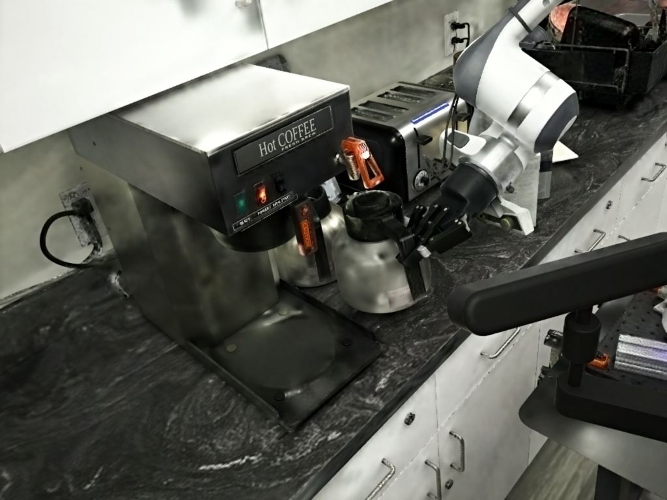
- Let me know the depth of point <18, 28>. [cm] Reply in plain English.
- Maybe 62 centimeters.
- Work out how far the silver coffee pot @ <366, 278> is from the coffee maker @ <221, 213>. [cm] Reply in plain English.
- That's roughly 35 centimeters.
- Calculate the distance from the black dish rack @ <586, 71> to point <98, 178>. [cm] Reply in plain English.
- Somewhere around 133 centimeters.
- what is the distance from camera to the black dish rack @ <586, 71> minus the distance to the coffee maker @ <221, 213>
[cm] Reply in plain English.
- I'd say 96 centimeters.
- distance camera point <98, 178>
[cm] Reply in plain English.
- 90 centimeters, roughly.
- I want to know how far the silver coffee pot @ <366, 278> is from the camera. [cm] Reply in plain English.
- I'd estimate 93 centimeters.
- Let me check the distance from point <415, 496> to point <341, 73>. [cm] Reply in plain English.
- My estimate is 98 centimeters.
